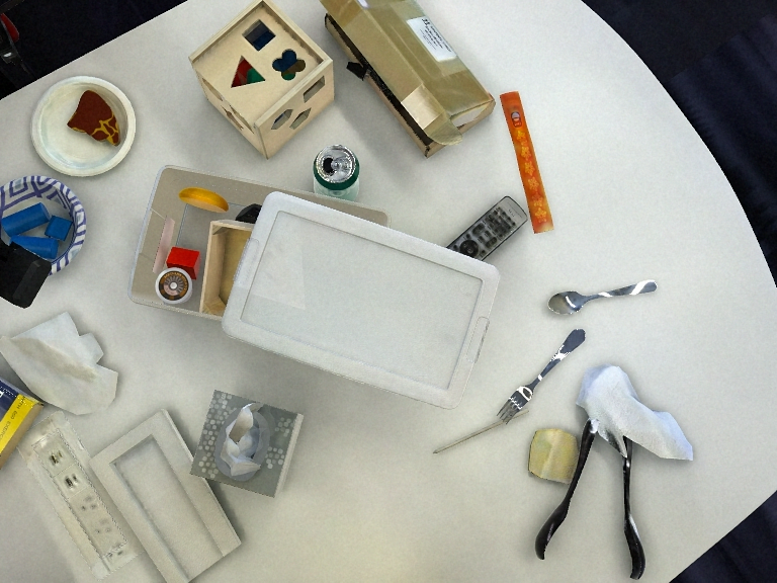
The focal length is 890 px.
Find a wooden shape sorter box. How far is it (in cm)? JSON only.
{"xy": [232, 43], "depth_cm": 122.0}
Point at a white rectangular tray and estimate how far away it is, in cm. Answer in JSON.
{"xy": [176, 546], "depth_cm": 122.5}
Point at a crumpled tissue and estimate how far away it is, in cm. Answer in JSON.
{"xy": [617, 397], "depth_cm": 125.6}
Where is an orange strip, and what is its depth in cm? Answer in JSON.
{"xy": [514, 118], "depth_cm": 135.0}
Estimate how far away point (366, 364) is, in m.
1.170
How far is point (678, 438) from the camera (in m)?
1.266
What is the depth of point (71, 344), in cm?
124.1
